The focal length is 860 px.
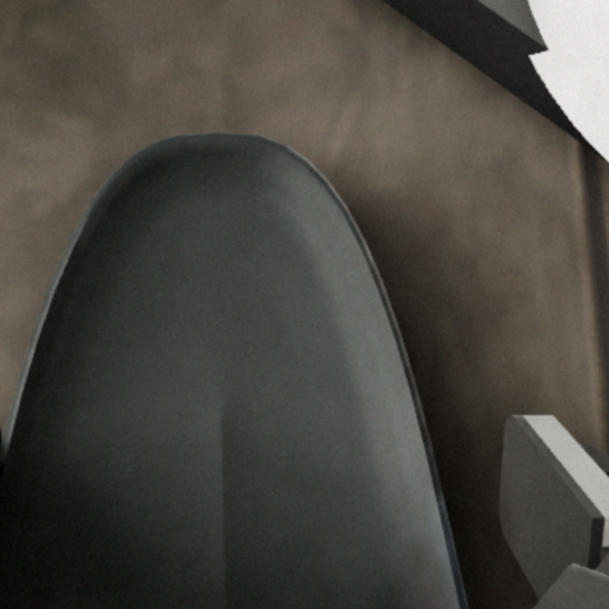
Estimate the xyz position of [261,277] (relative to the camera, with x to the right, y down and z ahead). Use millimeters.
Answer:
(-8, -5, 152)

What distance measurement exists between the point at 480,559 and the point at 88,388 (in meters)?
0.080

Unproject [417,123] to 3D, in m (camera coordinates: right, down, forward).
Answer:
(0.025, -0.040, 0.191)

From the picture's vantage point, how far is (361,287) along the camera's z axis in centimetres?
14.9

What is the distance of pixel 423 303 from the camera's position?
0.179m

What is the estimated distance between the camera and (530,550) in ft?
0.443

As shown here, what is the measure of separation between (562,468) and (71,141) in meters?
0.119

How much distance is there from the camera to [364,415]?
5.72 inches

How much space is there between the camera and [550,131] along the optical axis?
0.194 m

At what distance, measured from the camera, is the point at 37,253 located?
0.568 ft

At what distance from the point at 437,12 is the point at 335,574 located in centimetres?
12.1

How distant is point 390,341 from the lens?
14.6 cm

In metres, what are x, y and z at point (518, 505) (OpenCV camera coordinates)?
(0.034, 0.032, 0.141)

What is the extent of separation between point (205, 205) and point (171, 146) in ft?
0.039

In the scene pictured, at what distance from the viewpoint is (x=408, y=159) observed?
188 millimetres

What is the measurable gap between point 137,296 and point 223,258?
17 millimetres

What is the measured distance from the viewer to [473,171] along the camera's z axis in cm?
18.9
